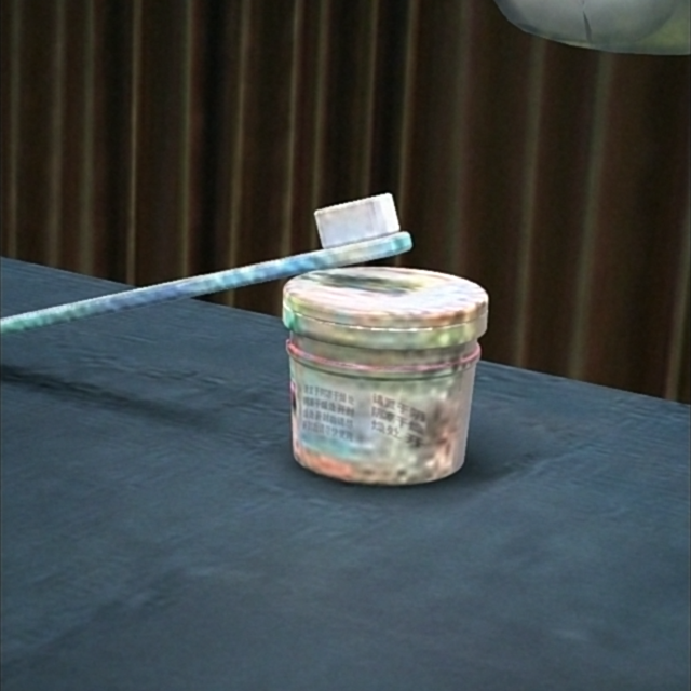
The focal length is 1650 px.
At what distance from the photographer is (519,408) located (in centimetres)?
49.3

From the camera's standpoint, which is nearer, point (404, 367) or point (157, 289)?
point (404, 367)

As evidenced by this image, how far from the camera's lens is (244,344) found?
0.551 meters

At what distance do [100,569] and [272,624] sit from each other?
0.047 m

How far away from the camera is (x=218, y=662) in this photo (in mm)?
325

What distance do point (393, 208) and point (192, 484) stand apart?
0.087 m

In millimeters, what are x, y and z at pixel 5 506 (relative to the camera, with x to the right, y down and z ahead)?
(-82, 39, 401)

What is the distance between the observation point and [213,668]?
0.322 meters

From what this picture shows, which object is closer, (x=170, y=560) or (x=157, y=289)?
(x=170, y=560)

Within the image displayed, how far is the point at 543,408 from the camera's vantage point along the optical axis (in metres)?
0.494

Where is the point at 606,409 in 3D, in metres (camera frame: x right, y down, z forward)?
(0.078, 0.019, 0.495)

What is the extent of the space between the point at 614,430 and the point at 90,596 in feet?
0.602

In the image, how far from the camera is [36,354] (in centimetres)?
53.1

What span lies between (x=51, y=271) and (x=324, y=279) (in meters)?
0.232

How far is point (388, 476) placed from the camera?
42.2cm

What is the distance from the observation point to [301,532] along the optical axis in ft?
1.285

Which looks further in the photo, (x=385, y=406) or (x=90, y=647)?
(x=385, y=406)
